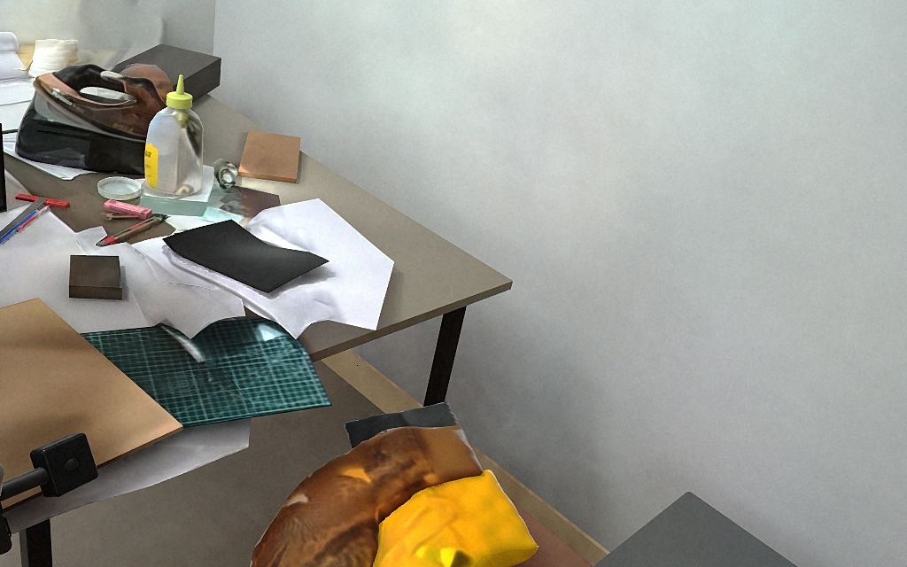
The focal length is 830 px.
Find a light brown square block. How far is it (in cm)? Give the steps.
Location: (281, 160)
Opposite edges: (242, 153), (298, 160)
Apparent span = √((298 − 242)² + (160 − 153)²) = 56 px
Real span ≈ 11.5 cm
Distance from the camera = focal length × real span / apparent span = 830 × 11.5 / 56 = 170.4 cm
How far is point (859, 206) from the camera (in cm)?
130.4
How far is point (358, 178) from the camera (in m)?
2.124
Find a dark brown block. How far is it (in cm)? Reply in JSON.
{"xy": [92, 283], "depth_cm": 119.4}
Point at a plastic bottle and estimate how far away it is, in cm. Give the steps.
Location: (166, 144)
Opposite edges: (173, 194), (174, 108)
Apparent span = √((174 − 173)² + (194 − 108)²) = 86 px
Real span ≈ 15.5 cm
Distance from the camera = focal length × real span / apparent span = 830 × 15.5 / 86 = 149.6 cm
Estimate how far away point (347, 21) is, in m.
2.015
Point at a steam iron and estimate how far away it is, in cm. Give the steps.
Location: (65, 120)
Opposite edges: (79, 169), (105, 69)
Apparent span = √((105 − 79)² + (169 − 69)²) = 103 px
Real span ≈ 19.0 cm
Distance from the camera = focal length × real span / apparent span = 830 × 19.0 / 103 = 153.1 cm
